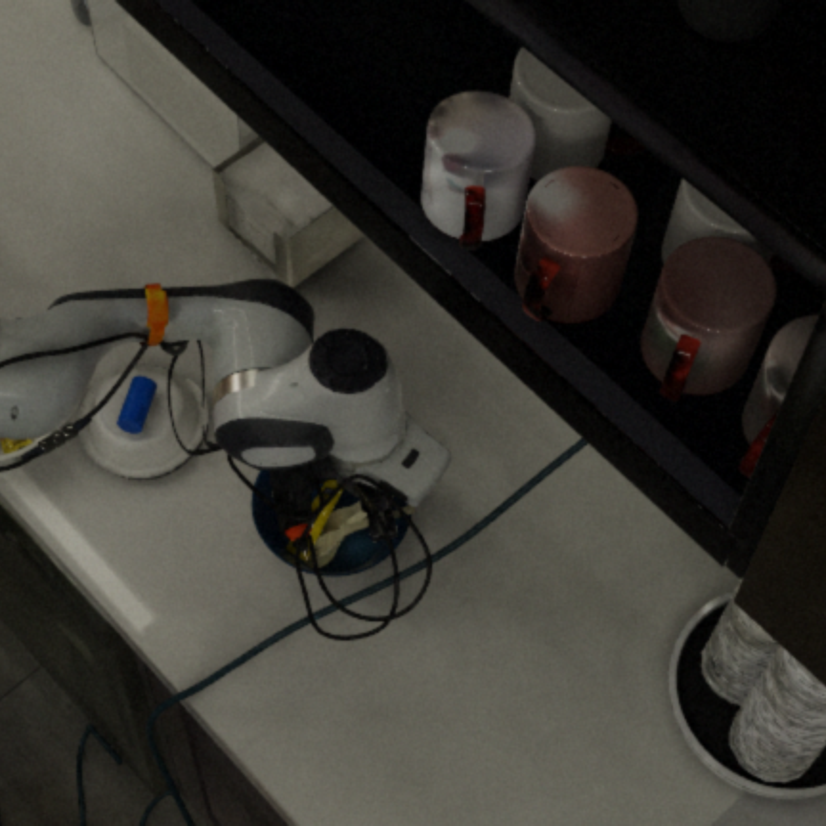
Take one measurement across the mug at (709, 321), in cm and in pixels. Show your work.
Physical size: about 8.0 cm
Opposite edges: (652, 303), (759, 338)
Size in pixels = sqrt((759 - 652)^2 + (338 - 303)^2) = 113 px
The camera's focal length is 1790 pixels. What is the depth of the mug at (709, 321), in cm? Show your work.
Distance = focal length * physical size / size in pixels = 1790 * 8.0 / 113 = 126.7 cm
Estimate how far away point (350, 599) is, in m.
1.87
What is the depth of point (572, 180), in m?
1.32
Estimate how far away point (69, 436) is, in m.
1.71
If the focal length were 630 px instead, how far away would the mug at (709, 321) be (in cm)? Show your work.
Distance = focal length * physical size / size in pixels = 630 * 8.0 / 113 = 44.6 cm
